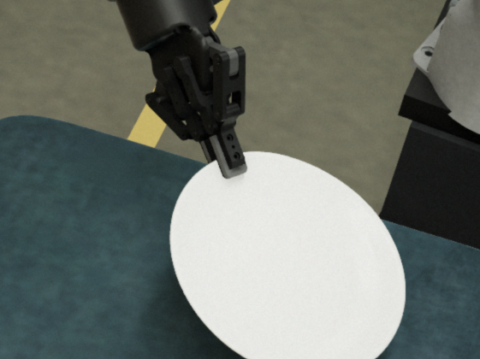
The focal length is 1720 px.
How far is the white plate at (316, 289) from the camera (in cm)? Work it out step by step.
True size ≈ 20.8 cm
Edges: (195, 174), (378, 355)
Size in the image = √((378 - 195)² + (355 - 174)²) = 257 px
Depth = focal length · true size / size in the image = 1720 · 20.8 / 257 = 139.2 cm
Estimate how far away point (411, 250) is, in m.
1.559
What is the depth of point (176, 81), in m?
1.424
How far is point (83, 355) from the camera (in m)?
1.424
